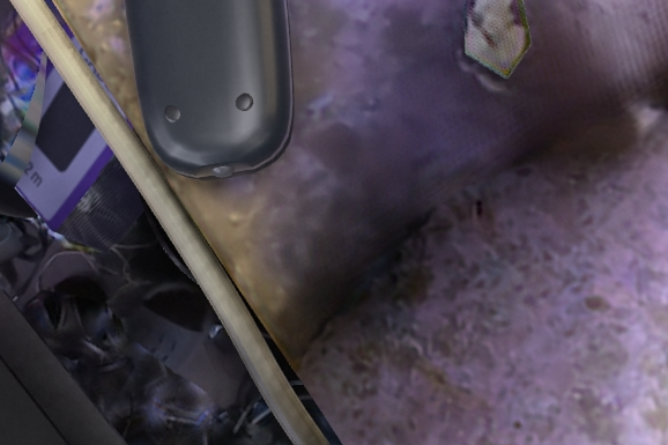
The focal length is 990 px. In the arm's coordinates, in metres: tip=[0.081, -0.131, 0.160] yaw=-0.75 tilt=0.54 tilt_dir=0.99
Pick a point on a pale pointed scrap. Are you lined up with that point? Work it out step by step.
Pale pointed scrap: pixel (488, 20)
Going straight down, the gripper lands at: (413, 309)
Gap right in the image ~ 0.016 m
Gap up in the image ~ 0.067 m
Image right, in the arm's axes = (cos(yaw), sin(yaw)) = (cos(-0.75), sin(-0.75)) = (0.732, -0.682)
Image up, in the arm's axes = (-sin(yaw), cos(yaw)) = (0.682, 0.732)
Move = gap right * image right + gap up * image up = 0.016 * (0.732, -0.682) + 0.067 * (0.682, 0.732) = (0.057, 0.038) m
Goal = tip + move = (0.081, -0.131) + (0.057, 0.038) = (0.138, -0.093) m
Distance to move = sqrt(0.057**2 + 0.038**2) = 0.069 m
Lined up (within 0.02 m)? 0.069 >= 0.02, so no
